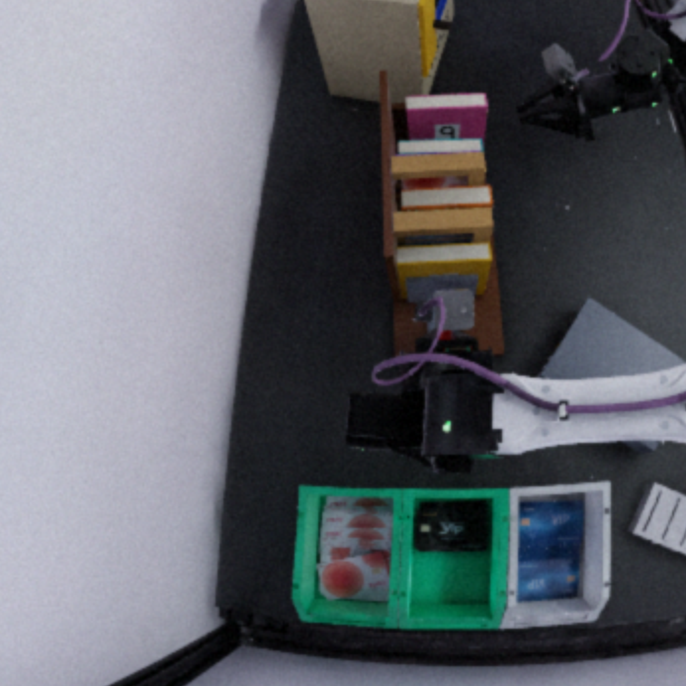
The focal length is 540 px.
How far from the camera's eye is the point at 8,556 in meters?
0.32

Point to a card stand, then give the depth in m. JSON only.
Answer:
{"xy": [655, 522], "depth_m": 0.595}

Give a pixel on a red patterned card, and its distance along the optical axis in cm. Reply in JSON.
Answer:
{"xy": [344, 572], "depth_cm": 65.4}

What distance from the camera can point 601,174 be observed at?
2.465 feet

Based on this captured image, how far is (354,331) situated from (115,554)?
429 millimetres

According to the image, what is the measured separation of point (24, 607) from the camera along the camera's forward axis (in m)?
0.33

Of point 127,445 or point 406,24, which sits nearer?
point 127,445

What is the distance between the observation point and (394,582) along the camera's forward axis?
1.914 feet

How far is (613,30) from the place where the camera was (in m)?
0.82

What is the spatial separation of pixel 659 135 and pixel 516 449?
2.187 ft

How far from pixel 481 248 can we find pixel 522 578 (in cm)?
41.7

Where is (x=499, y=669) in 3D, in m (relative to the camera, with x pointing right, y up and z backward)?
(0.210, -0.460, -0.647)

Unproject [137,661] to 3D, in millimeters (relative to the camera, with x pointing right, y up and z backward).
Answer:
(-214, -348, -490)

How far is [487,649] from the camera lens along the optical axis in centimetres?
65.2

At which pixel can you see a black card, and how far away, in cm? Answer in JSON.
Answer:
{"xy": [439, 524], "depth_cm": 65.6}

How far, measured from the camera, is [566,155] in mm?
769

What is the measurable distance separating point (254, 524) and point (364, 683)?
25.6 centimetres

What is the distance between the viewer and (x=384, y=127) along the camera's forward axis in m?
0.64

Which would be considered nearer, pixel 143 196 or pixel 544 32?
pixel 143 196

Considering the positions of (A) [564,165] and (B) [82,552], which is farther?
(A) [564,165]
